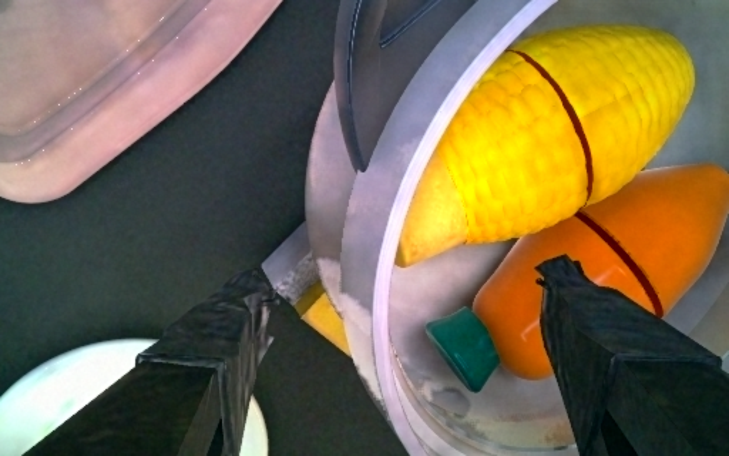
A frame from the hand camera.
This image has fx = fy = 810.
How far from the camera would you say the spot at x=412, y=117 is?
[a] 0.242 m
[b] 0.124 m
b

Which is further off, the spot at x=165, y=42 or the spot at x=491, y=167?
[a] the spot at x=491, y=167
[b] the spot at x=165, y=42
b

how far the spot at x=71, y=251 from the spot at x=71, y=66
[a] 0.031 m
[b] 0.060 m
b

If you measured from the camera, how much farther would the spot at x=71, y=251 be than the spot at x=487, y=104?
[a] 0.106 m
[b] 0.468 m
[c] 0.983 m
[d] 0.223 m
a

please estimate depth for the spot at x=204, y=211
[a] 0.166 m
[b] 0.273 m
b

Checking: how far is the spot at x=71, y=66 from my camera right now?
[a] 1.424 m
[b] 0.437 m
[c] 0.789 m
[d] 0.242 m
d

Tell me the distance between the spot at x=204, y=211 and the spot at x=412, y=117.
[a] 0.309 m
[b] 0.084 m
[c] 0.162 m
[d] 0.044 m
c

